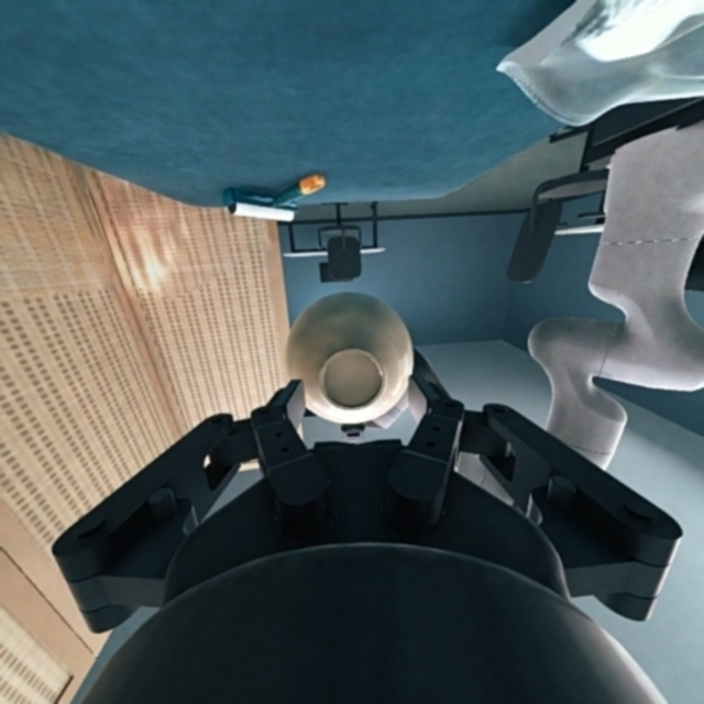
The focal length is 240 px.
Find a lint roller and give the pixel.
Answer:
(254, 201)

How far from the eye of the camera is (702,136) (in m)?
0.309

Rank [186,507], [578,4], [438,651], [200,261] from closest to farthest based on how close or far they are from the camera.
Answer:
[438,651] → [186,507] → [578,4] → [200,261]

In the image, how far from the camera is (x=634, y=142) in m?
0.353

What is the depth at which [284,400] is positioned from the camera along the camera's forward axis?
119mm

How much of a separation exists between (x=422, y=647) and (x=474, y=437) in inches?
3.76

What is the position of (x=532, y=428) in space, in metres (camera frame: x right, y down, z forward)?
(0.065, 0.027, 0.086)

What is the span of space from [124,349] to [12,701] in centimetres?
70.9

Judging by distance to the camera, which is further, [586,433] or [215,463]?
[586,433]

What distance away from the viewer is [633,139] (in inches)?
14.23

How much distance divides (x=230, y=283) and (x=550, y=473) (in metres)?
0.907

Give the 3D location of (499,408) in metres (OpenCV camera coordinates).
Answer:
(0.060, 0.023, 0.098)

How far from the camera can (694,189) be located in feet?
1.078

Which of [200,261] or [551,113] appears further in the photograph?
[200,261]

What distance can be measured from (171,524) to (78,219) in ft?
3.178

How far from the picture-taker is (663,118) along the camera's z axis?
32.8 cm

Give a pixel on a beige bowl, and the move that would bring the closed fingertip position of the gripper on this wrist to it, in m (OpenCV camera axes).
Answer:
(329, 344), offset (-0.019, -0.030, 0.017)

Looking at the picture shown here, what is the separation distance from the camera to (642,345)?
0.402 meters

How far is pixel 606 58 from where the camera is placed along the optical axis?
157 millimetres
